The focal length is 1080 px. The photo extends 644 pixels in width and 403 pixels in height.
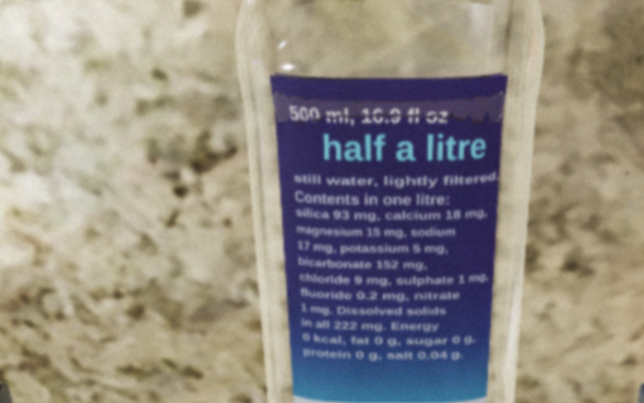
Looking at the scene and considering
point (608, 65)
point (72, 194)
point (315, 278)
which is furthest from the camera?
point (72, 194)

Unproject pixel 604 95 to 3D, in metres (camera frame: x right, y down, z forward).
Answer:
(0.070, -0.026, 0.264)

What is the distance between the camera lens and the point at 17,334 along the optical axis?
31.3cm

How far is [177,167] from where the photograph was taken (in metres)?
0.282

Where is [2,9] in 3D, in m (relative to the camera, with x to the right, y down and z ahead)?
(-0.077, -0.046, 0.264)

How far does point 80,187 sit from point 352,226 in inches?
3.94

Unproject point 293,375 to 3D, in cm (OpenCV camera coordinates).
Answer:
(-0.6, 3.8, 23.9)

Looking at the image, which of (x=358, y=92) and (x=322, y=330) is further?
(x=322, y=330)

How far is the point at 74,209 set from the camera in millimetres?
291

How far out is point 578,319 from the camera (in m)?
0.298

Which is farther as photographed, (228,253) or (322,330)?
(228,253)

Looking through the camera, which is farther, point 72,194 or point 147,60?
point 72,194

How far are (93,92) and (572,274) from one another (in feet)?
0.442

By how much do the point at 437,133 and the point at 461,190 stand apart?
14 mm

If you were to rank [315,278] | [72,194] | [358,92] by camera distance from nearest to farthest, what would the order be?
[358,92]
[315,278]
[72,194]

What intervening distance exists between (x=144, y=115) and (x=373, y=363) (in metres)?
0.090

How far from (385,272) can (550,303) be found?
91mm

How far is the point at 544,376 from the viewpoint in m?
0.308

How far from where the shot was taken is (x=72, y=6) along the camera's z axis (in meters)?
0.263

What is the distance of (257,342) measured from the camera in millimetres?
309

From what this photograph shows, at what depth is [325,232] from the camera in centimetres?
21.7

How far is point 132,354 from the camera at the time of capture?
0.314m

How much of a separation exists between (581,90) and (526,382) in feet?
0.302
